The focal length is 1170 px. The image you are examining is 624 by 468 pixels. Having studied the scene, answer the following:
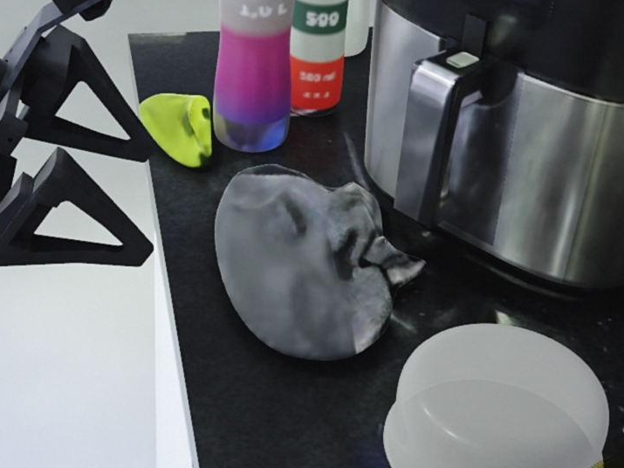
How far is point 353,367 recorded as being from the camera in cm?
87.7

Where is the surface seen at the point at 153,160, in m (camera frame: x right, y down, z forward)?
(-0.149, -0.069, 1.095)

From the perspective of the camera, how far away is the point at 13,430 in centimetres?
196.6

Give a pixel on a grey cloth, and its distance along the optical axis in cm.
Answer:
(314, 275), 91.1 cm

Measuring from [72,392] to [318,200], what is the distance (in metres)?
1.166

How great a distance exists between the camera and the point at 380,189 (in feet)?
3.458

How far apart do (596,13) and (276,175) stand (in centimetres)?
33.4

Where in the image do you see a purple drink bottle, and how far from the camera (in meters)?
(253,37), 1.049 meters

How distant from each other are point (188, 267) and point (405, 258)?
0.585 feet

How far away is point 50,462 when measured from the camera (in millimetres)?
1913

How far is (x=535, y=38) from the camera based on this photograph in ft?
2.801

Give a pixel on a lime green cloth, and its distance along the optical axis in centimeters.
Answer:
(188,147), 108.7 centimeters

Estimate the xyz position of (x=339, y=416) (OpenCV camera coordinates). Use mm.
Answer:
(19, 129, 834)

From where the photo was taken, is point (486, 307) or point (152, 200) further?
point (152, 200)

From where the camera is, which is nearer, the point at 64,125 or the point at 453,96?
the point at 64,125

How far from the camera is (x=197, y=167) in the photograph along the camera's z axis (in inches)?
42.31

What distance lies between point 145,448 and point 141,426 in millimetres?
52

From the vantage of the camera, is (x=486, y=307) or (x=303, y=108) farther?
(x=303, y=108)

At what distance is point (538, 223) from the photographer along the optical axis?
925 mm

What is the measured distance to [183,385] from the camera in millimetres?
863
